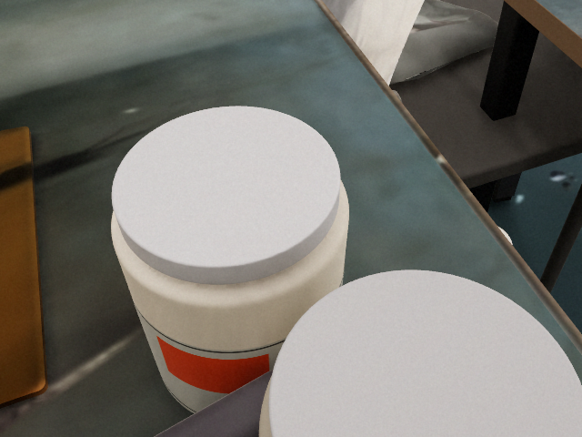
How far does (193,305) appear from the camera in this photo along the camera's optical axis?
21.1 cm

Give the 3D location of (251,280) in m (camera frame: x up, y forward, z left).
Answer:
(-0.021, 0.206, 0.013)

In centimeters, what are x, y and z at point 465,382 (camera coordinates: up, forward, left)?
(-4.0, 15.2, -4.2)

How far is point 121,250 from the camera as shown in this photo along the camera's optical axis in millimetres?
224

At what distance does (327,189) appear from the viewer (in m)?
0.22

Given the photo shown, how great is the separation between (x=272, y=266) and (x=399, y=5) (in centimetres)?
43.6

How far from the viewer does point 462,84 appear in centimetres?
78.0

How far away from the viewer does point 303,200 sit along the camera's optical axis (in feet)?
0.70

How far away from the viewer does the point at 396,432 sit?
0.14 metres

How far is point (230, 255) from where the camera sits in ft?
0.66

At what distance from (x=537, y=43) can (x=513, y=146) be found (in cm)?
21.0

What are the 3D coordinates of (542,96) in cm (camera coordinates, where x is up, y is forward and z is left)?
(14.8, 75.8, -30.5)

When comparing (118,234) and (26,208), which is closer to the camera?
(118,234)

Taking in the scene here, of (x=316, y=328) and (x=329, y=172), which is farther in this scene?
(x=329, y=172)

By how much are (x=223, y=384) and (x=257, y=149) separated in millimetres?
99

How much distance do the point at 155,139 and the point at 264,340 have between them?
0.283 ft

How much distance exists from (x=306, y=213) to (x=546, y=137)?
58.3cm

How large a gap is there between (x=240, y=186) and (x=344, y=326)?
0.248ft

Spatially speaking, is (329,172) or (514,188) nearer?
(329,172)

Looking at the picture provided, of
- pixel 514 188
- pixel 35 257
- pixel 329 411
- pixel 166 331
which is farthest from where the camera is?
pixel 514 188

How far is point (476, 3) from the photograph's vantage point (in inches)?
35.38

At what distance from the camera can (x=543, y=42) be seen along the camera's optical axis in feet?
2.72

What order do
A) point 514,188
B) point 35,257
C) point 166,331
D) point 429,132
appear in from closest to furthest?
point 166,331 < point 35,257 < point 429,132 < point 514,188
